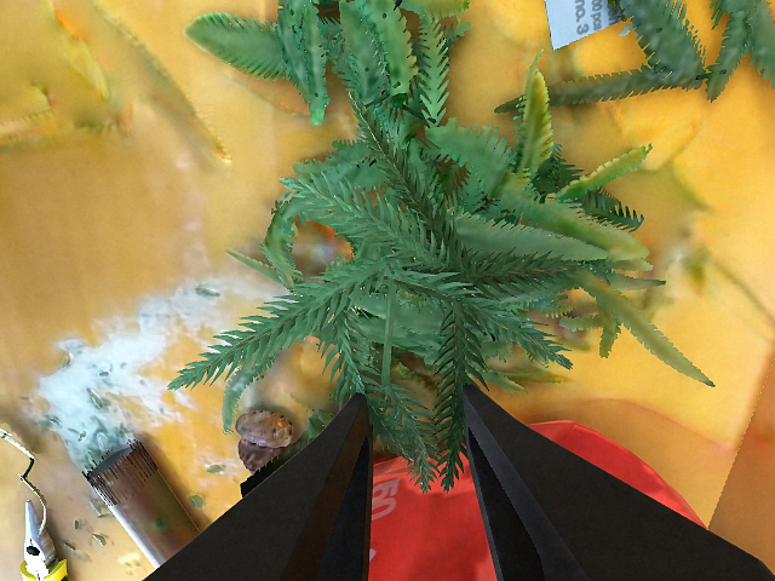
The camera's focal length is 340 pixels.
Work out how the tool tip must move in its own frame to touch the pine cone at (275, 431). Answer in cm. Left by 8.3 cm, down by 9.7 cm, forward by 7.8 cm.
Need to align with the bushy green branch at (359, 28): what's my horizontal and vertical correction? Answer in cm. Left by 2.2 cm, up by 12.2 cm.
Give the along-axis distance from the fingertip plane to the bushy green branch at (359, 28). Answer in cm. 9.3 cm.
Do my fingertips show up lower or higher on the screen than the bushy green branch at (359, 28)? Lower.
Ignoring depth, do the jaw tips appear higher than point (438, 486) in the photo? Yes.
